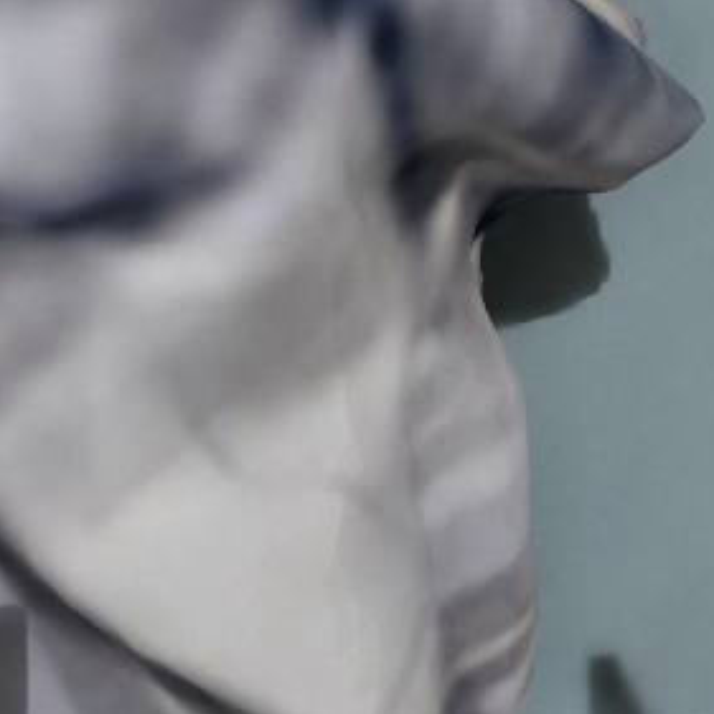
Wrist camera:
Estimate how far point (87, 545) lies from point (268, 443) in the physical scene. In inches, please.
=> 0.7 inches
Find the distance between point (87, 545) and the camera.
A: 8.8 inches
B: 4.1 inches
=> B
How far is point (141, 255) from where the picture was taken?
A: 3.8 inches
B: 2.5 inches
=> A
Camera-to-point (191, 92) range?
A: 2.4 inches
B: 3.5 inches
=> B
